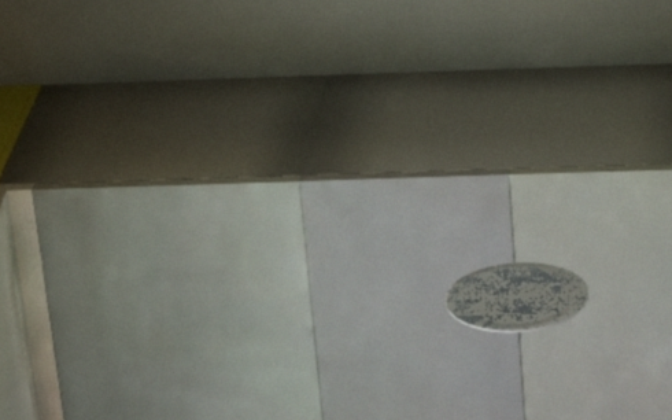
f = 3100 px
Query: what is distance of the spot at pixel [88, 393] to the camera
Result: 4.60 metres
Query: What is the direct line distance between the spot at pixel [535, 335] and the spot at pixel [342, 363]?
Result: 0.29 metres
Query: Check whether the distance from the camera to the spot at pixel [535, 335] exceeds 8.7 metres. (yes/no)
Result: No
